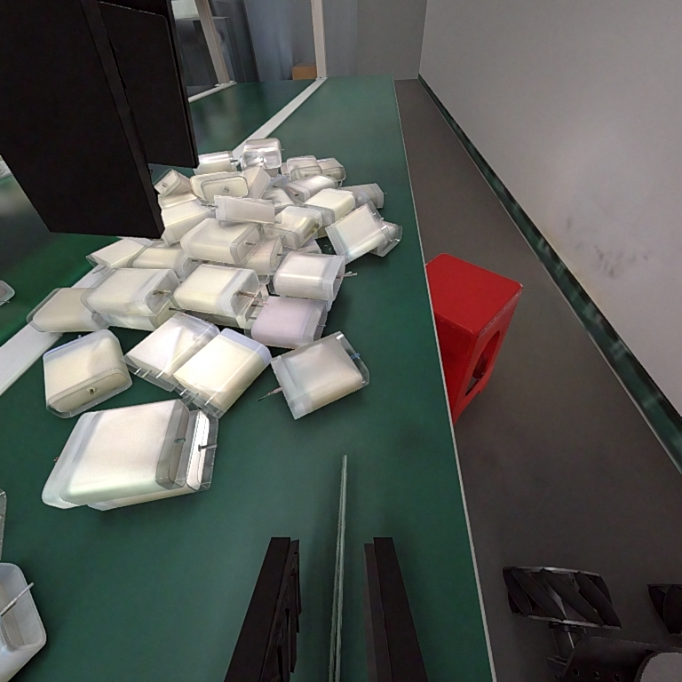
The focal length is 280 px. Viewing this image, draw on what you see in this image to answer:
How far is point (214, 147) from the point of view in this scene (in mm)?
583

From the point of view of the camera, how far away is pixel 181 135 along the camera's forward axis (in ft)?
0.384

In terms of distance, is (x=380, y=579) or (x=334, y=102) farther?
(x=334, y=102)

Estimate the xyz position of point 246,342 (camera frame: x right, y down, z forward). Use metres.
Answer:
(-0.064, 0.001, 0.188)

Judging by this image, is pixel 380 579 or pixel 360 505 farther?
pixel 360 505

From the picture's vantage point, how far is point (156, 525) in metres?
0.136

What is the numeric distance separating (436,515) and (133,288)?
243mm

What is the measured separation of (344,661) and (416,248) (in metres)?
0.294

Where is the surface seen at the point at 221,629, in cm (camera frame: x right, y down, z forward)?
(-4.7, 11.5, 11.1)

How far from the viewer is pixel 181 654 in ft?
0.352

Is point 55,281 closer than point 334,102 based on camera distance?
Yes

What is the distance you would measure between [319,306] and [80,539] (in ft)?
0.585

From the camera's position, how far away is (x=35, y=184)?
2.81 inches

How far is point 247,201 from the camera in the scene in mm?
220

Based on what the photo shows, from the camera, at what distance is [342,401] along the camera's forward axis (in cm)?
17.6

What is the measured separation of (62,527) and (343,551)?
0.456 ft

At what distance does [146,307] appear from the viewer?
0.200 meters
